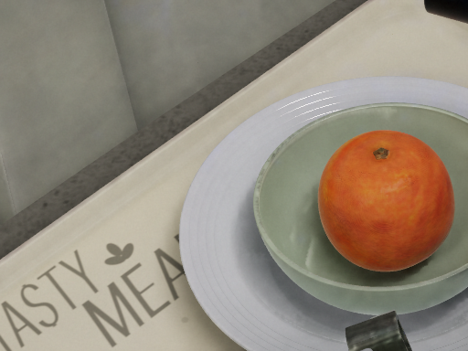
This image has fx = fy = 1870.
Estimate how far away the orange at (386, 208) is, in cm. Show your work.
True size ≈ 7.8 cm
Edge pixels: (386, 129), (386, 271)
Apparent size = 271 - 129 = 142 px
Depth = focal length * true size / apparent size = 1870 * 7.8 / 142 = 102.7 cm
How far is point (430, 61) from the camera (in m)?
1.173
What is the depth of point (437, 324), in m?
1.025
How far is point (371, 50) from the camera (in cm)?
118.5
